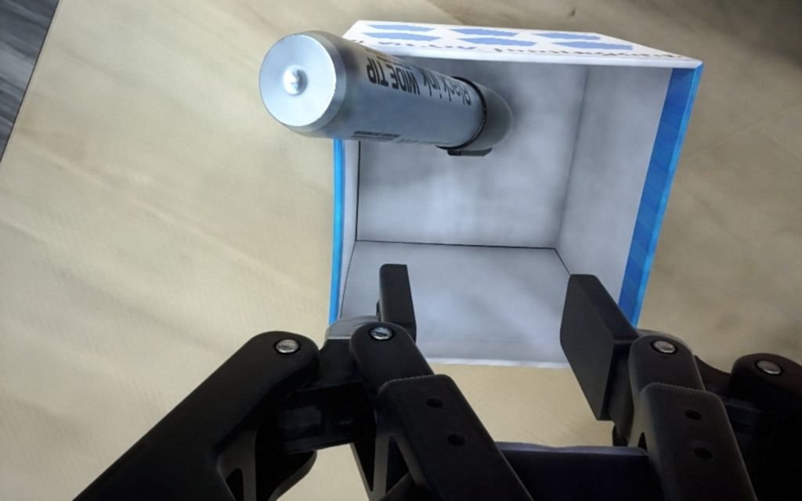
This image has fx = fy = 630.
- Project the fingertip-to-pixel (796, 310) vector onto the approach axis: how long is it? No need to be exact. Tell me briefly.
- About 4 inches.
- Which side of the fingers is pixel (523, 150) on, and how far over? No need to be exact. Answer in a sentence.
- My estimate is 1 inch right.
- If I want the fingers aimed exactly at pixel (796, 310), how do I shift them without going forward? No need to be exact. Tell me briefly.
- 6 inches right and 2 inches down, then it's aligned.
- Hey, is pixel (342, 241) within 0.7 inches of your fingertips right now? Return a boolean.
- False
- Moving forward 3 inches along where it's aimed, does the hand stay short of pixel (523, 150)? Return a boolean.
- True
